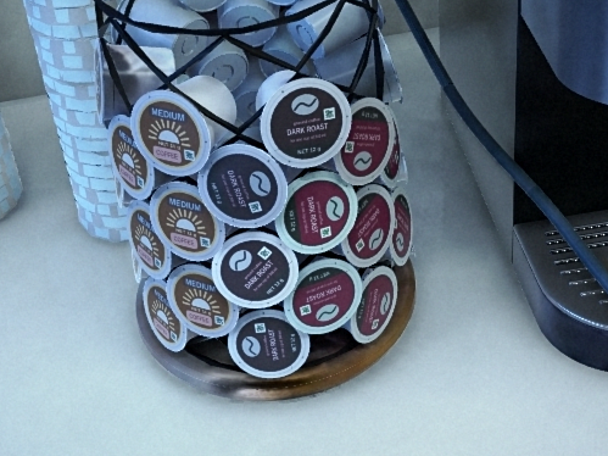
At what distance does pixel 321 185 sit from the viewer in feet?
2.347

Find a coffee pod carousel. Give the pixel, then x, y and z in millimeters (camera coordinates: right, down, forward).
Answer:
[252,216], at (-29, -6, 700)

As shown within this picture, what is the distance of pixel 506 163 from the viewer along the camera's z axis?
0.824 m

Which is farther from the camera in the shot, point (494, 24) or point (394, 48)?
point (394, 48)

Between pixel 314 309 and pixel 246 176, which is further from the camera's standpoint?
pixel 314 309

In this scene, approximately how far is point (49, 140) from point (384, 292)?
39.3 cm

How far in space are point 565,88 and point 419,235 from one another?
0.579 ft

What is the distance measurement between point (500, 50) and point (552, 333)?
18.7 cm

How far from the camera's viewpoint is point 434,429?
780 mm

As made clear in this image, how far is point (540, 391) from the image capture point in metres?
0.797

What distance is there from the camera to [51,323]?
885 millimetres

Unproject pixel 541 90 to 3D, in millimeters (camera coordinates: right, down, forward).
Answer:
(150, -86, 797)

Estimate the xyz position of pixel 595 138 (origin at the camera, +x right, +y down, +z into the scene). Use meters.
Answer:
(0.190, -0.059, 0.827)

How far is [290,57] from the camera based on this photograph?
0.790m

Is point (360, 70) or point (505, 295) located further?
point (505, 295)

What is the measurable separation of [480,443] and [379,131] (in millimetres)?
203

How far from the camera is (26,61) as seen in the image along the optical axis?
3.596 ft

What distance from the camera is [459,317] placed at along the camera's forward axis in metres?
0.855
